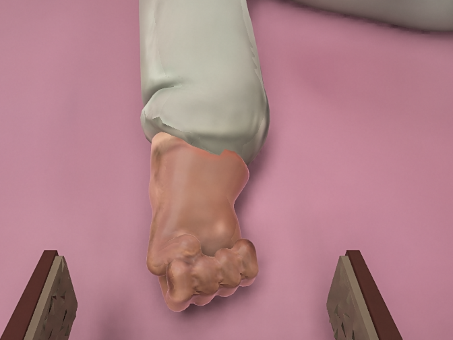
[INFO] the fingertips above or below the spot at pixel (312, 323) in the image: above
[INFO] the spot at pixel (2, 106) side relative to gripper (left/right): left
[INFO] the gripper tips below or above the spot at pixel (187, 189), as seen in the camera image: below
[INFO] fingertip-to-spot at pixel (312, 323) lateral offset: 41 millimeters right
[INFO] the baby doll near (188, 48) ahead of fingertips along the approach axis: 73 millimeters
